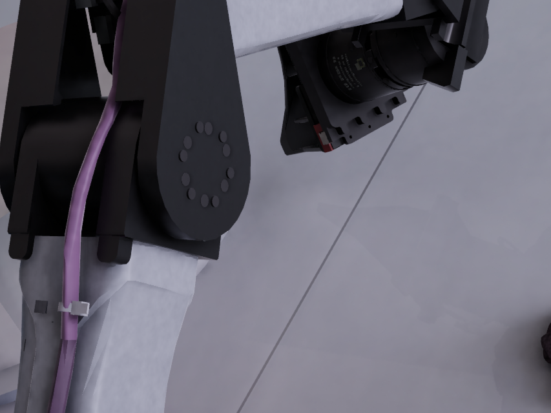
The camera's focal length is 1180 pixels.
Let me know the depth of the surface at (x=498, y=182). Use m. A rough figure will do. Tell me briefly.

Close to 0.82 meters.

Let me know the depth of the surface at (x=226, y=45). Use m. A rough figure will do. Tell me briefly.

Close to 0.50 meters.

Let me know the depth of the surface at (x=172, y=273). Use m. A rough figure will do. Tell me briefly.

Close to 0.49 meters.

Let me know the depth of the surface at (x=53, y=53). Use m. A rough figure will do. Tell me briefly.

Close to 0.51 meters.

